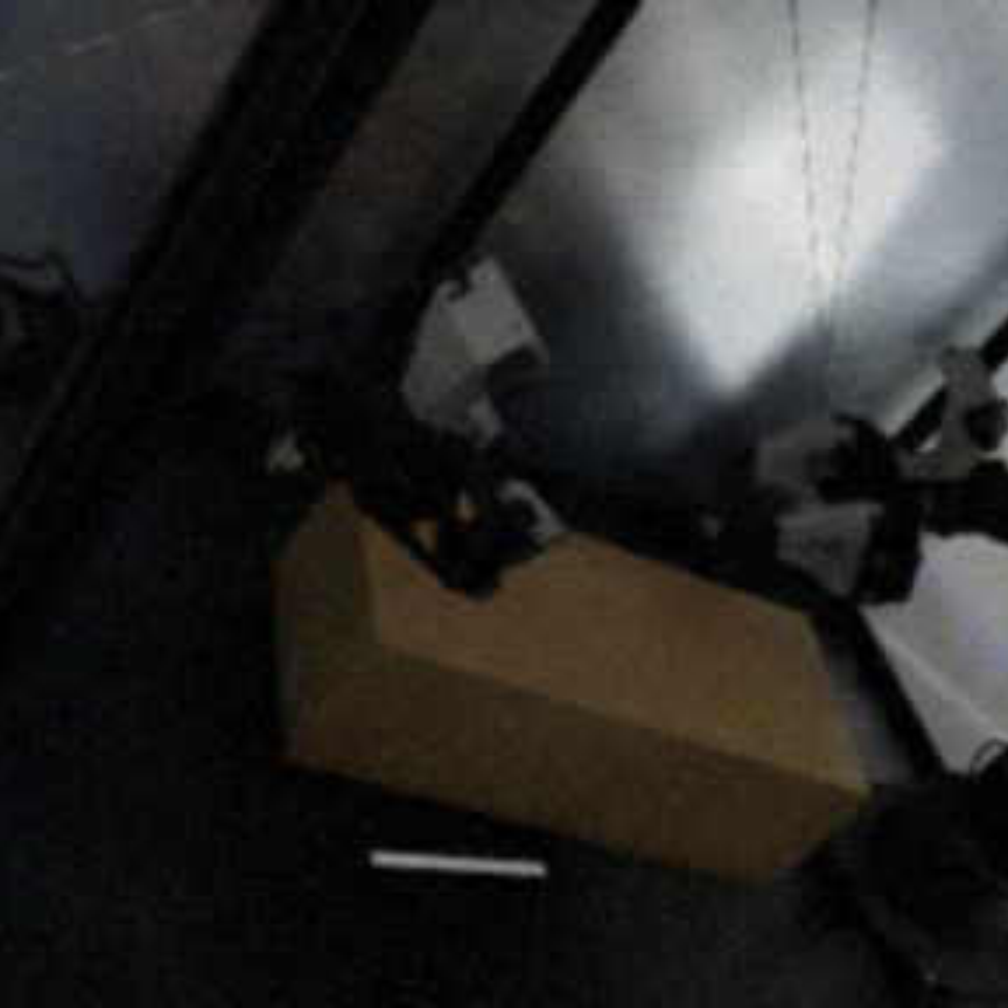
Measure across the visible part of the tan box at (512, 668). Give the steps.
Physical size ≈ 45.2 cm
Edges: (273, 605), (856, 759)
Size in pixels = sqrt((856 - 273)^2 + (759 - 605)^2) = 603 px
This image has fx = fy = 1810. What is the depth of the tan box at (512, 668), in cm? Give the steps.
Distance = focal length * physical size / size in pixels = 1810 * 45.2 / 603 = 135.7 cm
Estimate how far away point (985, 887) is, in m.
1.41
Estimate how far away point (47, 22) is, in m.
1.18
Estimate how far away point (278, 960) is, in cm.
110.7
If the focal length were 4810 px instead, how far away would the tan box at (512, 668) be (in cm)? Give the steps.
Distance = focal length * physical size / size in pixels = 4810 * 45.2 / 603 = 360.6 cm
